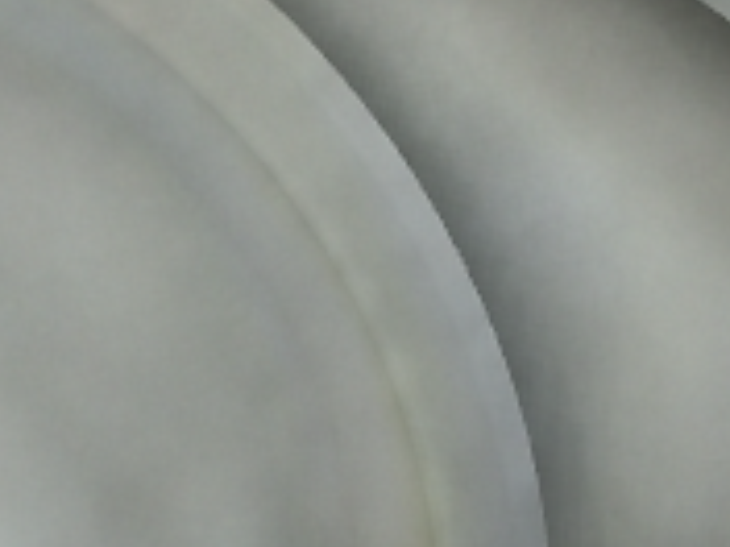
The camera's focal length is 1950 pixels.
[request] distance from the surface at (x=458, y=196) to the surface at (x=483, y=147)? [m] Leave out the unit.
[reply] 0.005
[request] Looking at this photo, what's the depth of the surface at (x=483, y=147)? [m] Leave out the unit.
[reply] 0.172
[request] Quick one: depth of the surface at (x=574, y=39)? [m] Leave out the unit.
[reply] 0.168
